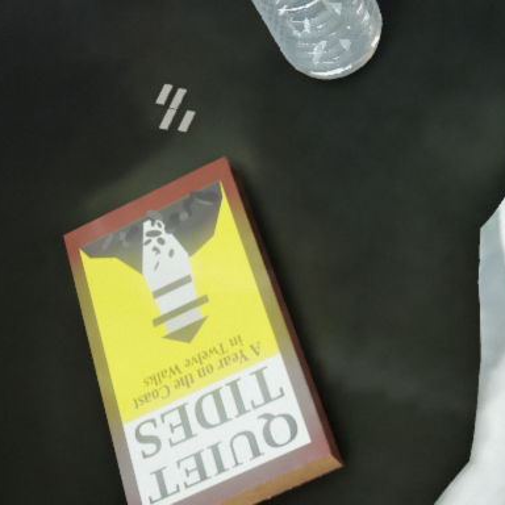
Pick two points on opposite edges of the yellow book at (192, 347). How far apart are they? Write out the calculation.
True size ≈ 10.7 cm
Edge pixels: (98, 381), (288, 313)
Size in the image = √((288 - 98)² + (381 - 313)²) = 202 px
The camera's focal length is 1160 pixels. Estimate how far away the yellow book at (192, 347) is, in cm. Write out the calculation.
Depth = focal length · true size / size in the image = 1160 · 10.7 / 202 = 61.4 cm
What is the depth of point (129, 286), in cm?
63.0
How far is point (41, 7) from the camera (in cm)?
79.3
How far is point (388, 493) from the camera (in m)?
0.545
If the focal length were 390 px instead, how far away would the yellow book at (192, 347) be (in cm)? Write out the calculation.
Depth = focal length · true size / size in the image = 390 · 10.7 / 202 = 20.7 cm
